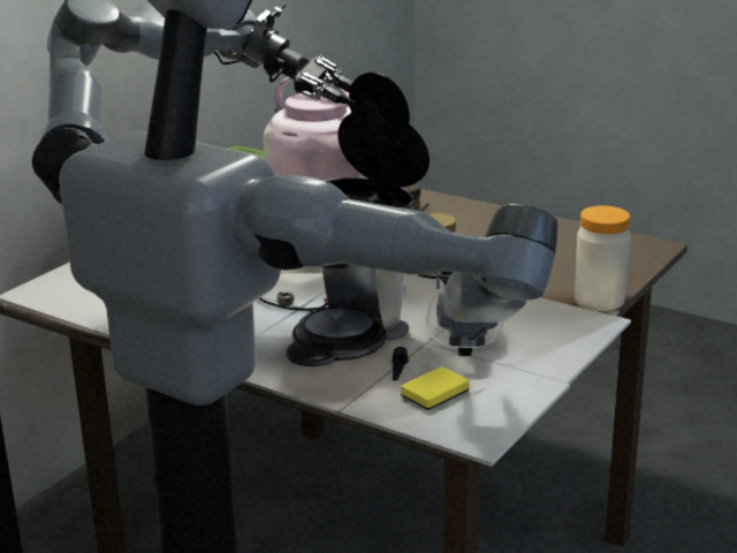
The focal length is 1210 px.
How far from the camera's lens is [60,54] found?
209.4 cm

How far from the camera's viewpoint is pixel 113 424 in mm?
3619

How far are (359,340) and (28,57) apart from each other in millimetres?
1276

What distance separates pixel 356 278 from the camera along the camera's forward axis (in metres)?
2.453

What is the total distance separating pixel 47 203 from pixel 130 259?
4.981ft

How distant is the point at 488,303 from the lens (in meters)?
1.707

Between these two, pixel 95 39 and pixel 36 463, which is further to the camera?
pixel 36 463

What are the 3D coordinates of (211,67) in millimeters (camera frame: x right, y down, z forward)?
(-473, -630, 3642)

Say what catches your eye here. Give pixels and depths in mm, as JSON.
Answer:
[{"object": "jar", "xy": [598, 257], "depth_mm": 2482}]

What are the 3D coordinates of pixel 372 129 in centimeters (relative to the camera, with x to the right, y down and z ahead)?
(0.8, -28.9, 238.7)

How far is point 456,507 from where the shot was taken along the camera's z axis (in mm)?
2261

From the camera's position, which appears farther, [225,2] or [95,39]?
[95,39]

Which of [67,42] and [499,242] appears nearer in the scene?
[499,242]

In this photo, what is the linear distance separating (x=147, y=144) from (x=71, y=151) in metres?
0.169

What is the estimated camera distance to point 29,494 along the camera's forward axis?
3.382 m

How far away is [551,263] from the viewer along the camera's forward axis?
1.564 metres

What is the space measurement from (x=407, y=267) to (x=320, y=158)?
106.8 centimetres

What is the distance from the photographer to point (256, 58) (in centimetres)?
238.5
